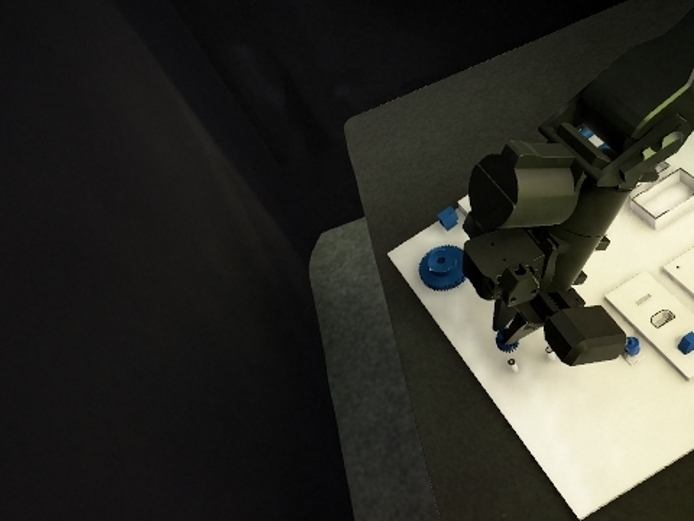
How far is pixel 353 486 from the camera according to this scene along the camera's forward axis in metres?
1.580

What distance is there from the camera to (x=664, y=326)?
0.639 metres

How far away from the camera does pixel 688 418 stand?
592mm

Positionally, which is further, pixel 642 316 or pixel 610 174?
pixel 642 316

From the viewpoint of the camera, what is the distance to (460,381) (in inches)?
27.52

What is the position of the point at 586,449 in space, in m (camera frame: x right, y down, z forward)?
(0.227, 0.178, 0.608)

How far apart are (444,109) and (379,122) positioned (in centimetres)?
10.2

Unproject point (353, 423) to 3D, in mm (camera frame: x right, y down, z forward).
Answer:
(18, 429, 1678)

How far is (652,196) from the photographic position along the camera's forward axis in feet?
2.404

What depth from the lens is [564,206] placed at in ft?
1.597

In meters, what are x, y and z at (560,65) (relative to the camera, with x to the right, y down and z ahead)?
(0.305, -0.278, 0.918)

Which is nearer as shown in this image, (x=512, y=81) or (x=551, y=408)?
(x=551, y=408)

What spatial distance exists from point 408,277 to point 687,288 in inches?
11.91

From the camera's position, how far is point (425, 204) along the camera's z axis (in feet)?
2.824

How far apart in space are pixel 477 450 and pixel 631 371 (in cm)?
17.0

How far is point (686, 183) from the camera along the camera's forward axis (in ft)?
2.384

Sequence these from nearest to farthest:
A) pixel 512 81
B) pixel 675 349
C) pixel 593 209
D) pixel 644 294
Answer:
pixel 593 209, pixel 675 349, pixel 644 294, pixel 512 81

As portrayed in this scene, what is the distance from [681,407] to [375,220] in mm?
433

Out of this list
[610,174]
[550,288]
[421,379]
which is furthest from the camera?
[421,379]

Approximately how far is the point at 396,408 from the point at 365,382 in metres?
0.123

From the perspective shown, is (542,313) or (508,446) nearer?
(542,313)

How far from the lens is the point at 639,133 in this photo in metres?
0.457

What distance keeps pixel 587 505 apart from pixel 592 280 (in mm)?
241
